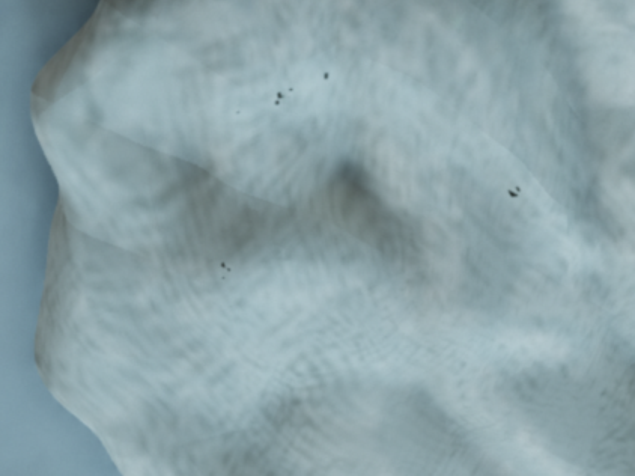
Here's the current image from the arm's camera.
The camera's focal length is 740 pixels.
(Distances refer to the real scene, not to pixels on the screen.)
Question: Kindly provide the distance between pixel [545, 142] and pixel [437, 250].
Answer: 2.7 centimeters

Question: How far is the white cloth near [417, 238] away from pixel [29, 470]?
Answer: 11.0 centimeters

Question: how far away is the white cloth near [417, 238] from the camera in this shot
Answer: 13.1 centimeters

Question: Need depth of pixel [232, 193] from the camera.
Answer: 13.2 centimeters

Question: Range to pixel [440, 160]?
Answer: 12.6 centimeters

